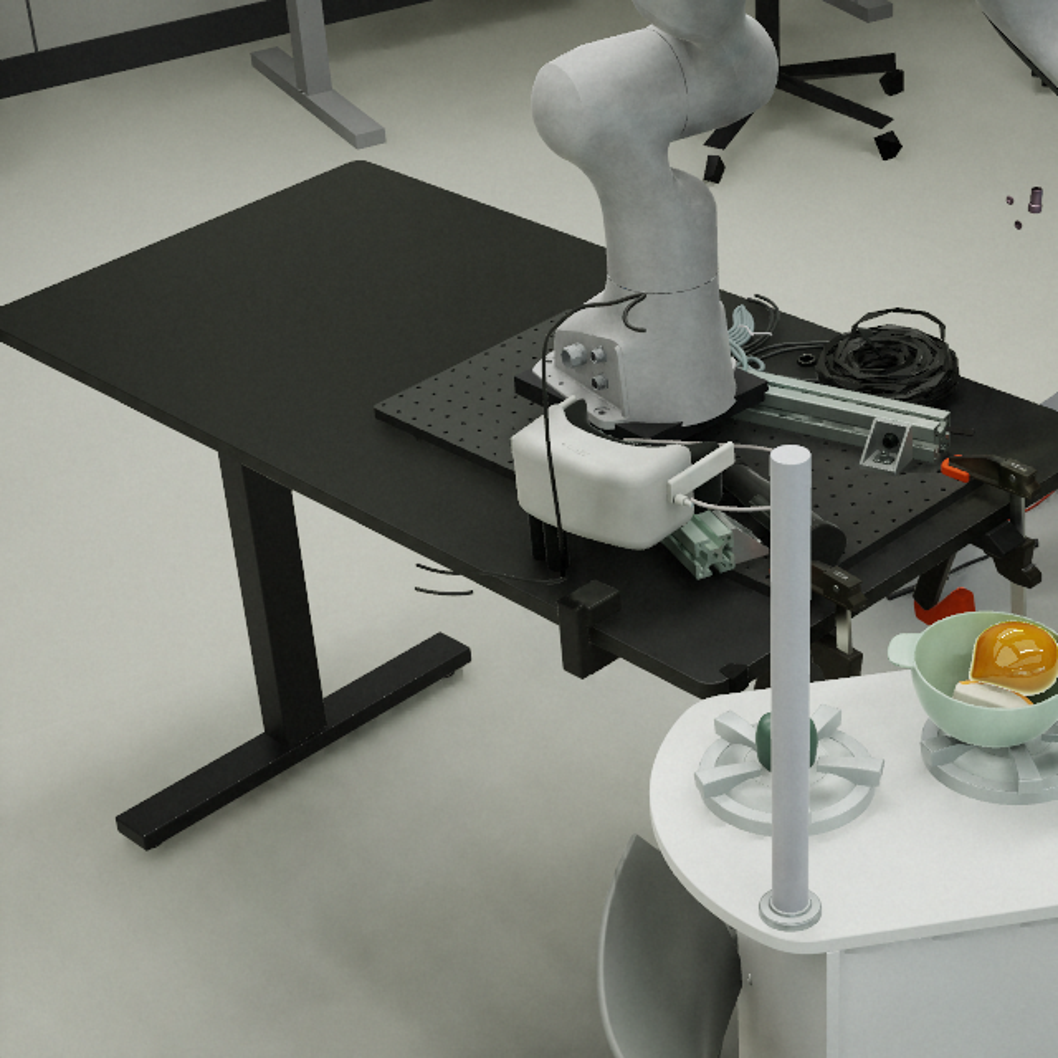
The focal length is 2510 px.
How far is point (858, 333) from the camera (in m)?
2.697
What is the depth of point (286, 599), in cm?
332.5
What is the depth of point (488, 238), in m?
3.085
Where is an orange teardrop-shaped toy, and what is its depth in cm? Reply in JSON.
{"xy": [1015, 668], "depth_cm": 182.8}
